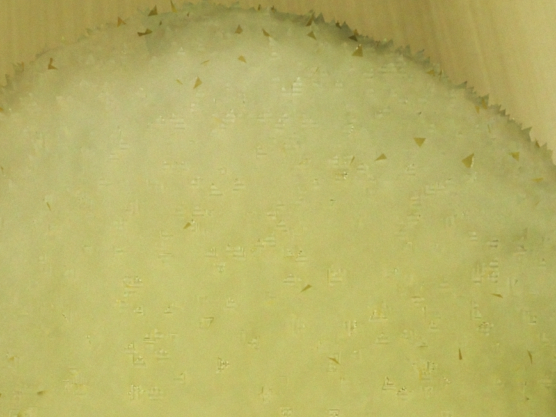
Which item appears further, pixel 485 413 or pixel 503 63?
pixel 503 63

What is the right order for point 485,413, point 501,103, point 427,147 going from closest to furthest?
point 485,413 → point 427,147 → point 501,103

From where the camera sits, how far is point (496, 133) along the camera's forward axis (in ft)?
0.490

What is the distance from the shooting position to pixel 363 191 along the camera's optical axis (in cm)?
12.6

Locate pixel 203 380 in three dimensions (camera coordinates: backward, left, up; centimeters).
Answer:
(-10.9, 1.0, -2.4)

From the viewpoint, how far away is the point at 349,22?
268mm

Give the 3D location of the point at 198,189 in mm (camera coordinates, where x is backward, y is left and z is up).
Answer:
(-124, 13, 3)

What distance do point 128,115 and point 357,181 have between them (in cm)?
4.2

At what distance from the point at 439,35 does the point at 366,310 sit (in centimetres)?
17.4

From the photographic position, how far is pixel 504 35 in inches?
10.45

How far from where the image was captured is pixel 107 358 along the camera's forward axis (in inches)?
4.39

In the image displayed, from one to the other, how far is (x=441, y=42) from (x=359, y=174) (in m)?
0.152

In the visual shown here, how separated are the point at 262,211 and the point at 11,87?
0.235 feet

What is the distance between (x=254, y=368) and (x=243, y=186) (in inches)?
1.16

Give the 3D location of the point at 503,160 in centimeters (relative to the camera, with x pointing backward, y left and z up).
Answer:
(-14.4, -4.2, 0.9)

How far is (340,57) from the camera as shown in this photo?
0.150 metres

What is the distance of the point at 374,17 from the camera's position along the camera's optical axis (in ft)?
0.882

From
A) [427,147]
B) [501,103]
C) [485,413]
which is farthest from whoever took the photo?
[501,103]

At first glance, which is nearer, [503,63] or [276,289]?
[276,289]

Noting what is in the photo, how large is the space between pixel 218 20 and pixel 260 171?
5.1 centimetres

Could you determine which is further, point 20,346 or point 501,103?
point 501,103

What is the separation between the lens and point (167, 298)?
116 mm

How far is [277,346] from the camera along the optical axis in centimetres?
11.1
